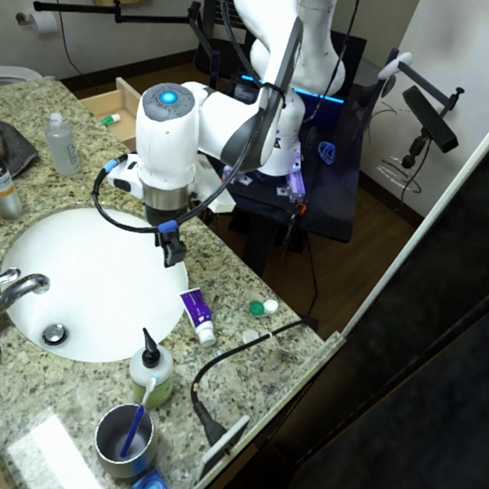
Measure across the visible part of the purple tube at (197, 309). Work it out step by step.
True span ≈ 4.3 cm
Endpoints: (188, 315), (207, 305)
Apparent span = √((207 − 188)² + (315 − 305)²) = 21 px
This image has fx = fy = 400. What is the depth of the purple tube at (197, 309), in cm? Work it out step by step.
Depth = focal length × true span ÷ apparent span = 400 × 4.3 ÷ 21 = 81.9 cm
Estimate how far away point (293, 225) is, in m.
1.23
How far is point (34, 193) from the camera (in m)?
0.96
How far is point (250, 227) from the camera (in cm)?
137.7
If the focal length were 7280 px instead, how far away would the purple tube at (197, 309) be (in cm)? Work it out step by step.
Depth = focal length × true span ÷ apparent span = 7280 × 4.3 ÷ 21 = 1490.7 cm
